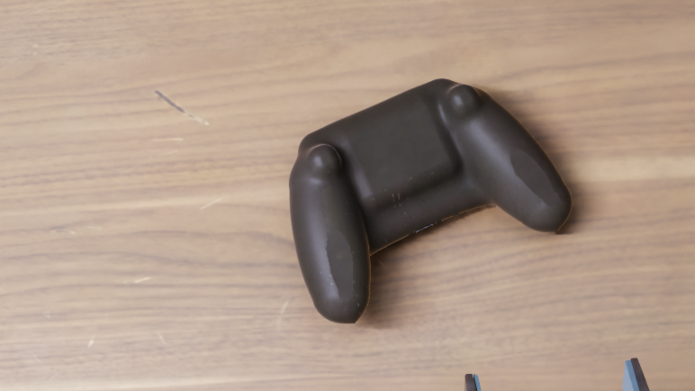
Estimate the distance between the camera and the black game controller near column 420, row 170. Give it in meters. Answer: I'd say 1.47 meters.
What's the 3D distance the black game controller near column 420, row 170 to pixel column 302, row 150, in meters? Answer: I get 0.07 meters.
Tell me how far into the scene pixel column 242, row 98 sits, measured from the camera. Give it in meters. Answer: It's 1.53 meters away.
i need the depth for pixel column 444, row 289
Give it in meters. Answer: Somewhere near 1.49 meters.
